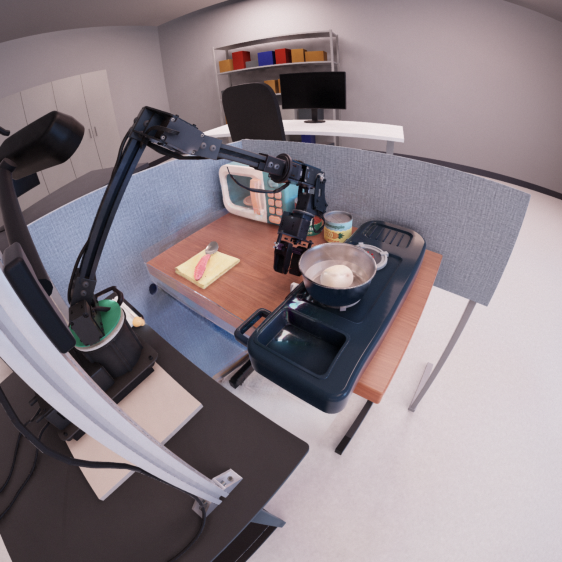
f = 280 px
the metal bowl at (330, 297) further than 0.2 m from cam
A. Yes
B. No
A
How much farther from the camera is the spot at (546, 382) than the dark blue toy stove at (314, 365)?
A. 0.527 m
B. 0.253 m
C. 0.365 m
A
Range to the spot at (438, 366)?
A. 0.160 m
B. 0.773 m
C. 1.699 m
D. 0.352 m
B
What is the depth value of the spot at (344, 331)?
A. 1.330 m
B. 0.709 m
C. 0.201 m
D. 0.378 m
D
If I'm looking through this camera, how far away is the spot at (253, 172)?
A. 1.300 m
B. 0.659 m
B
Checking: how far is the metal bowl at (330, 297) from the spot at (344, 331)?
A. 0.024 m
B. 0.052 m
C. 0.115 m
B
